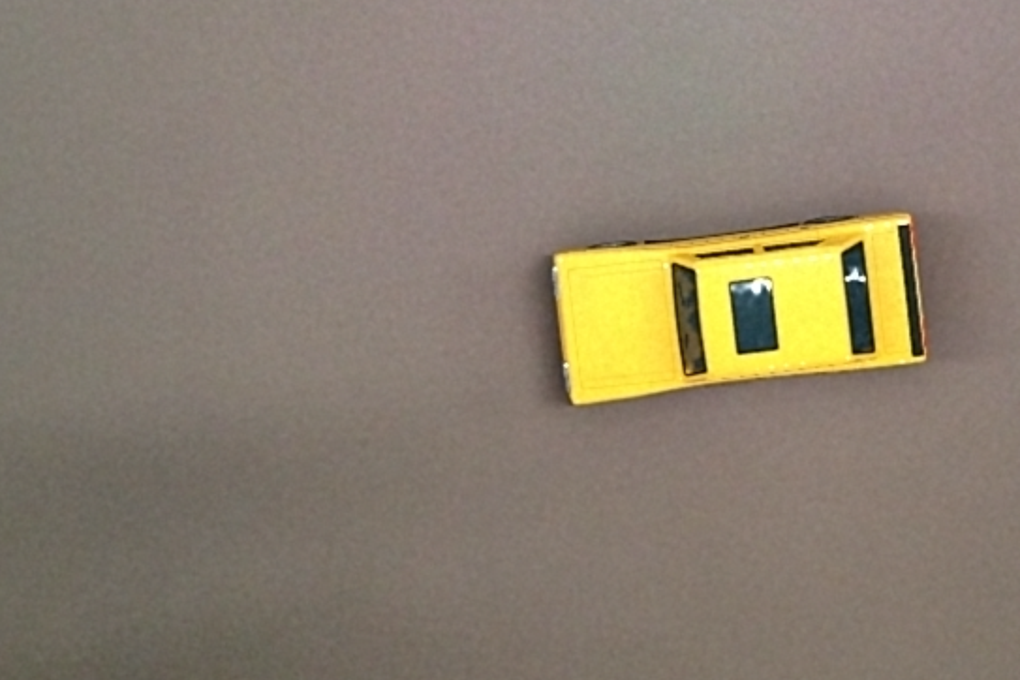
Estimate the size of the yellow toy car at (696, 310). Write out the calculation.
Real size ≈ 10.7 cm
Opposite edges: (559, 327), (918, 285)
Size in the image = √((918 − 559)² + (327 − 285)²) = 361 px
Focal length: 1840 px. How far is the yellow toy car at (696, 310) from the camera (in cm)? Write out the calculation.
Depth = focal length × real size / size in the image = 1840 × 10.7 / 361 = 54.5 cm
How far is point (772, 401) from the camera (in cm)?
57.6
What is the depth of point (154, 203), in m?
0.567
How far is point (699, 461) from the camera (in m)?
0.575
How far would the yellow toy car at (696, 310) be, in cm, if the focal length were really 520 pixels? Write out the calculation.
Depth = focal length × real size / size in the image = 520 × 10.7 / 361 = 15.4 cm
